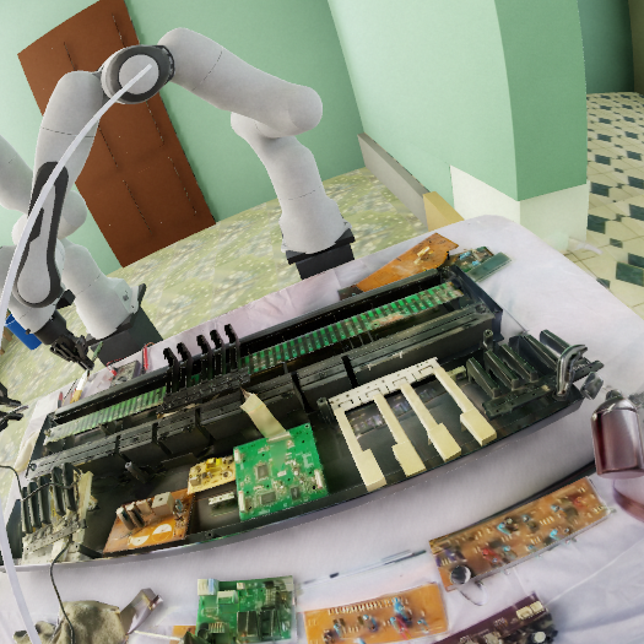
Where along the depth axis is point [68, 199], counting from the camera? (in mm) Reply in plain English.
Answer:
That's 736 mm.
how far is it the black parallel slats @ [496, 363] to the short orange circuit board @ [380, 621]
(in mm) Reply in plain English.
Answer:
Estimated: 344 mm.
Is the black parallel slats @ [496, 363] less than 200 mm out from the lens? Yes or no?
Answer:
No
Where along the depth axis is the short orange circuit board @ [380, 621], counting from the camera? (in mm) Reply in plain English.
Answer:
Roughly 321 mm from the viewpoint.
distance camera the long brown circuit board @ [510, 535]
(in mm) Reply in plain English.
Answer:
Close to 344 mm.
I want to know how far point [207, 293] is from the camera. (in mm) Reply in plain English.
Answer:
Maybe 2225 mm.
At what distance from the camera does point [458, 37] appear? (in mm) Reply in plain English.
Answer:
The depth is 1007 mm.
